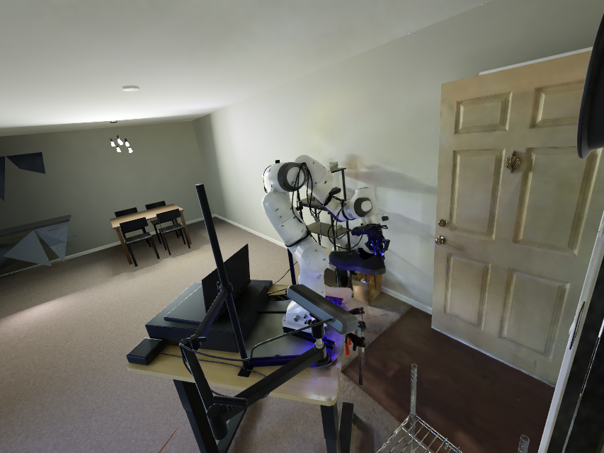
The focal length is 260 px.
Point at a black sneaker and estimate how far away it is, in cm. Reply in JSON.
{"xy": [335, 257], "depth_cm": 139.6}
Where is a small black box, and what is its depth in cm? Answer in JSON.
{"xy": [149, 350], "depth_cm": 114.4}
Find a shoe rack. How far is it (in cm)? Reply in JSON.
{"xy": [411, 415], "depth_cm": 121.9}
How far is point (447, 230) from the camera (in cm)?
203.2
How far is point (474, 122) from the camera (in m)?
1.682
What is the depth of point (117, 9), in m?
1.162
